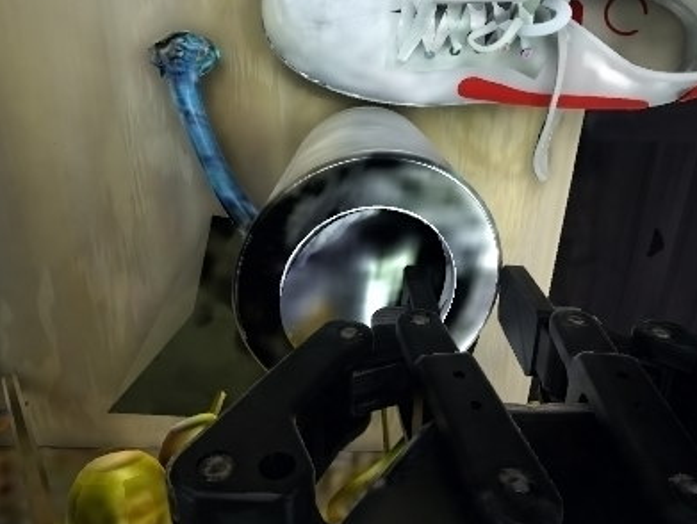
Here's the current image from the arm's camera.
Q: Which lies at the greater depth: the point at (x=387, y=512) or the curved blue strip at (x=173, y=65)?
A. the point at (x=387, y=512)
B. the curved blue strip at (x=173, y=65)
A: B
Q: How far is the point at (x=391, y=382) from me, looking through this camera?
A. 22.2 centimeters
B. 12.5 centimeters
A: B
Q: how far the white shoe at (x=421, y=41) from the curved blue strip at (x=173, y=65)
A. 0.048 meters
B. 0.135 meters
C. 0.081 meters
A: B
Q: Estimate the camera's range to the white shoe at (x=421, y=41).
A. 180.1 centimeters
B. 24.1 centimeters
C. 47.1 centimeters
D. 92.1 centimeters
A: B
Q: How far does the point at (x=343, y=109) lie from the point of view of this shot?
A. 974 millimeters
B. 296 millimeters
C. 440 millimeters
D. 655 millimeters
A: B
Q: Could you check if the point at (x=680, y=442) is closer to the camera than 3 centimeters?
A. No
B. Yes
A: A
